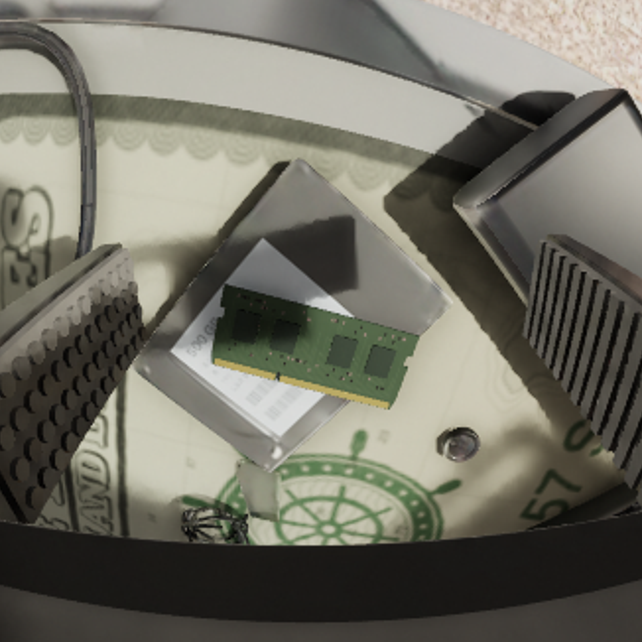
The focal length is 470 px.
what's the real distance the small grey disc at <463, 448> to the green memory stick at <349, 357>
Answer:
roughly 66 millimeters
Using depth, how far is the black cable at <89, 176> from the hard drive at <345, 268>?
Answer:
roughly 96 millimeters
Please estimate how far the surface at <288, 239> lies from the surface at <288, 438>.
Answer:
roughly 75 millimeters
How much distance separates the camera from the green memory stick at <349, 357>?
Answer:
roughly 158 millimeters
